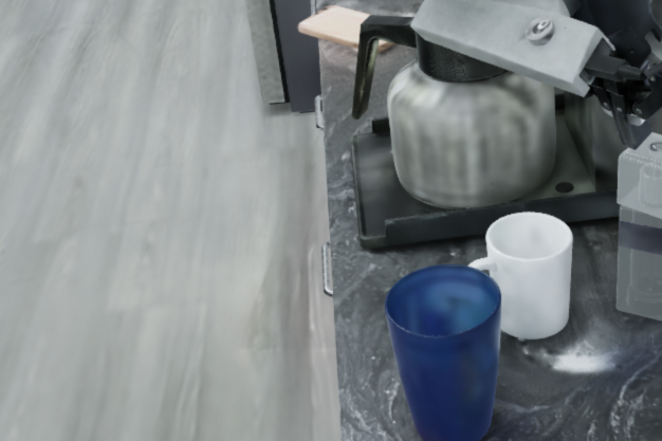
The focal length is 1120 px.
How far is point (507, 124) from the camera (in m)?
1.050
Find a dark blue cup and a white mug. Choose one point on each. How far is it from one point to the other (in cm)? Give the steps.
Dark blue cup: pixel (462, 363), depth ≈ 78.2 cm
White mug: pixel (519, 261), depth ≈ 89.6 cm
Gap across the image ≈ 8.5 cm
Depth gap = 89.6 − 78.2 = 11.4 cm
Straight-line distance = √(gap across the image² + depth gap²) = √(8.5² + 11.4²) = 14.2 cm
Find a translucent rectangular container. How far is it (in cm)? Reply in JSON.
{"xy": [649, 239], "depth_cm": 90.5}
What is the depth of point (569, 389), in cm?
88.5
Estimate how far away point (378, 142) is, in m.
1.230
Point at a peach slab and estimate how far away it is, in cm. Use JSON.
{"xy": [327, 25], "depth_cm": 152.0}
